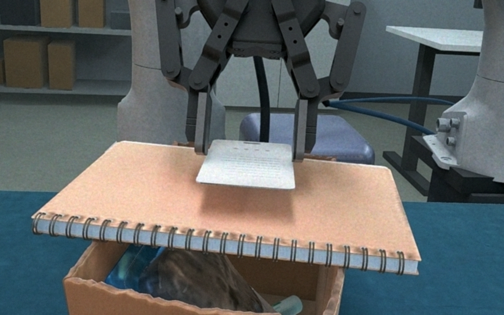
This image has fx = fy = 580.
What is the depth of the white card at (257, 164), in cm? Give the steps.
Actual span ≈ 5.7 cm
Endpoints: (204, 160), (293, 167)
Span in the image = √((293 − 204)² + (167 − 160)²) = 89 px
Depth = focal length × actual span / span in the image = 580 × 5.7 / 89 = 37.1 cm
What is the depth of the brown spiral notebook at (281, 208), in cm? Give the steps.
Actual span ≈ 21.4 cm
Endpoints: (67, 185), (408, 222)
Span in the image = √((408 − 67)² + (222 − 185)²) = 343 px
Depth = focal length × actual span / span in the image = 580 × 21.4 / 343 = 36.2 cm
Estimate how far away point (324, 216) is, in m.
0.351
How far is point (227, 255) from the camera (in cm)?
53.1
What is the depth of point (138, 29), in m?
0.736
